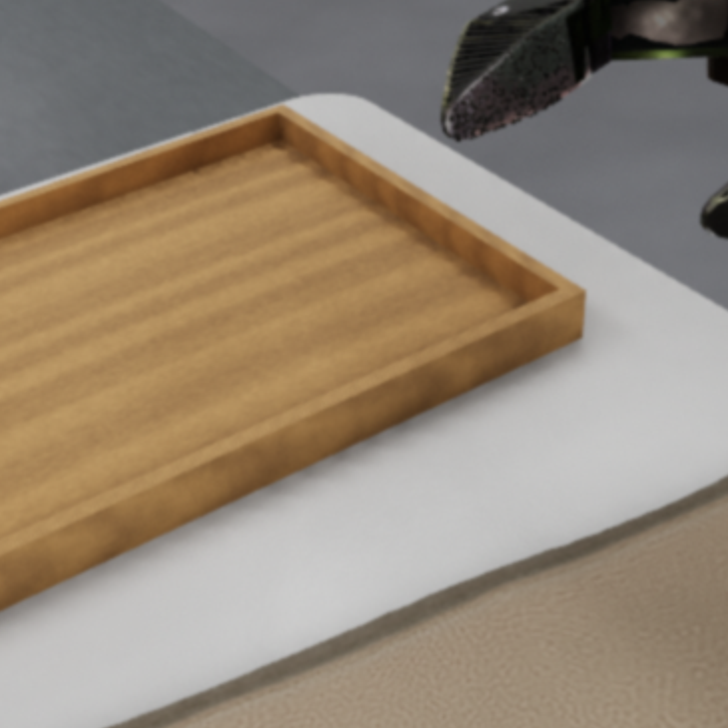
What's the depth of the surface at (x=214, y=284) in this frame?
58.9 cm
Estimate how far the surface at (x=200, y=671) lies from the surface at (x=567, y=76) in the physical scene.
23.1 cm
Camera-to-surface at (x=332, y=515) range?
46.2 cm
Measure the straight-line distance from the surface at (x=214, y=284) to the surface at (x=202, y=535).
17.0 cm
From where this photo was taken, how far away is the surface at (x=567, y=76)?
39.7 cm
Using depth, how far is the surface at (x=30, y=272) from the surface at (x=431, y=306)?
20.8 cm
